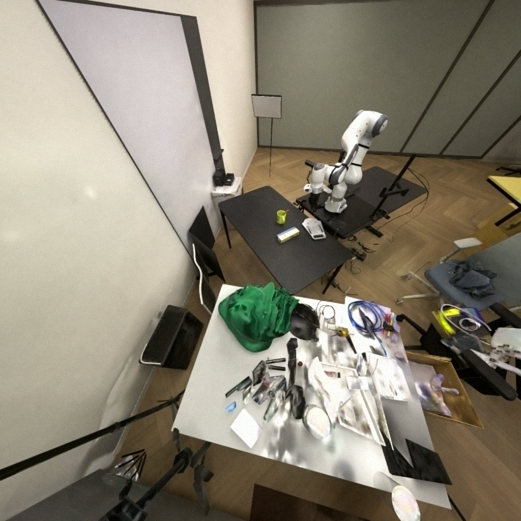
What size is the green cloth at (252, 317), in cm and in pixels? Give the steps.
True size ≈ 43.8 cm
Opposite edges: (233, 334), (286, 290)
Size in the image = sqrt((286 - 233)^2 + (334 - 290)^2) = 69 px
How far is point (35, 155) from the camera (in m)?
0.650
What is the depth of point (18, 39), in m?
0.576
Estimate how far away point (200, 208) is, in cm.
194.0
